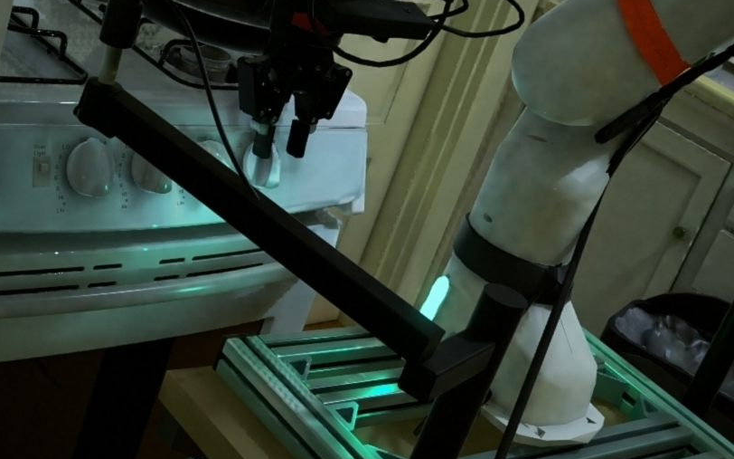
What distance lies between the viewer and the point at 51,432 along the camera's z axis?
4.272ft

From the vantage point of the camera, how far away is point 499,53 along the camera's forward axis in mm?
2624

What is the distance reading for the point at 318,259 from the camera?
0.785 metres

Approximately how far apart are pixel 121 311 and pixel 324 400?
10.27 inches

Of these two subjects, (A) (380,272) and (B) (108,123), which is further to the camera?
(A) (380,272)

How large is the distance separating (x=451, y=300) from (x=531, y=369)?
127mm

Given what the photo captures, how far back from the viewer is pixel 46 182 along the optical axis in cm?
112.8

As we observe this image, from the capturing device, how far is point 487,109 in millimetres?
2707

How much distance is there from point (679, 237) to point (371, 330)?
179.6 centimetres

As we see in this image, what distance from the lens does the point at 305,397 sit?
112.2 centimetres

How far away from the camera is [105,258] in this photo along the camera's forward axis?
1.209m

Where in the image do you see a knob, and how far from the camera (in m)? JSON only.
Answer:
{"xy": [98, 164], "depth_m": 1.135}

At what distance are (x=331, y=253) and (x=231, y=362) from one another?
40.2 centimetres

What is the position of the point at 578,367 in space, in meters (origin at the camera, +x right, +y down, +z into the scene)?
(0.203, 0.132, 1.189)

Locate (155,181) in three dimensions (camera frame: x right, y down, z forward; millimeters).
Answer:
(-203, -46, 1190)

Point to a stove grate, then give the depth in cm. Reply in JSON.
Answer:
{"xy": [28, 30], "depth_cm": 117.3}

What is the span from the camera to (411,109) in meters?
2.734

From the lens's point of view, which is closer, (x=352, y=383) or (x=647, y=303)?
(x=352, y=383)

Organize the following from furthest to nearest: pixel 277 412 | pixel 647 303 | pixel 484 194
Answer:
1. pixel 647 303
2. pixel 484 194
3. pixel 277 412
